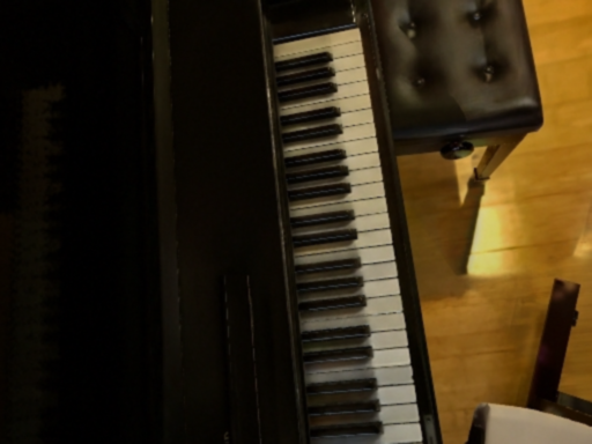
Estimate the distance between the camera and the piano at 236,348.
Roughly 545 millimeters.
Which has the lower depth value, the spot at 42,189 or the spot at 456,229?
The spot at 42,189.
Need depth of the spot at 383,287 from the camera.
Roughly 669 millimeters.
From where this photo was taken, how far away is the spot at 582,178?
Roughly 1399 millimeters.
